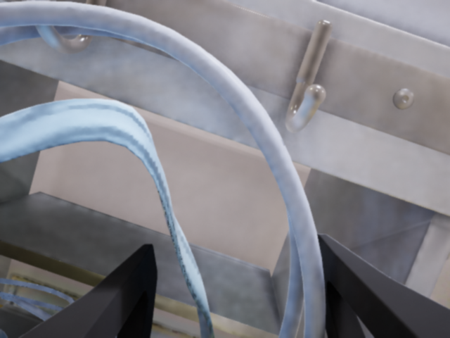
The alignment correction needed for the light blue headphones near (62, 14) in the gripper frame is 4.4 cm to the left and 7.2 cm up.
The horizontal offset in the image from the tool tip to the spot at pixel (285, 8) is 2.0 cm to the right.
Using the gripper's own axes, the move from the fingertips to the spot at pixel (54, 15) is 4.6 cm to the left, 7.2 cm up and 0.9 cm forward.
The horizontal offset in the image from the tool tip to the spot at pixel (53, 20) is 4.7 cm to the left.
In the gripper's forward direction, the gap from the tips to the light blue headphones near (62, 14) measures 0.8 cm.
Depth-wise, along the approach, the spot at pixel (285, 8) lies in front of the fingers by 5.5 cm.
